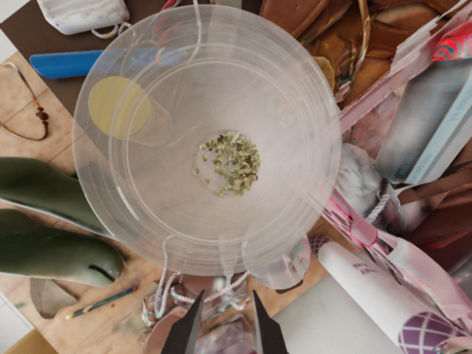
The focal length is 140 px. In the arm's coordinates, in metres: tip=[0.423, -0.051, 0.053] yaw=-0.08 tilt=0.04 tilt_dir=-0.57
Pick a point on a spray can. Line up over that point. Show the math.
Spray can: at (389, 300)
Going straight down, the gripper lands at: (229, 226)
Offset right in the image ~ 0.159 m
Offset up in the image ~ -0.022 m
Image right, in the arm's axes = (cos(yaw), sin(yaw)) = (cos(-0.08), sin(-0.08)) = (0.997, -0.080)
Image up, in the arm's axes = (-sin(yaw), cos(yaw)) = (0.080, 0.997)
Move = offset right * image right + offset up * image up = 0.159 * (0.997, -0.080) + (-0.022) * (0.080, 0.997) = (0.157, -0.035) m
Target = tip + move = (0.423, -0.051) + (0.157, -0.035) = (0.580, -0.086) m
Length of the move = sqrt(0.157**2 + (-0.035)**2) = 0.161 m
Lined up already (within 0.02 m)? 0.161 >= 0.02, so no
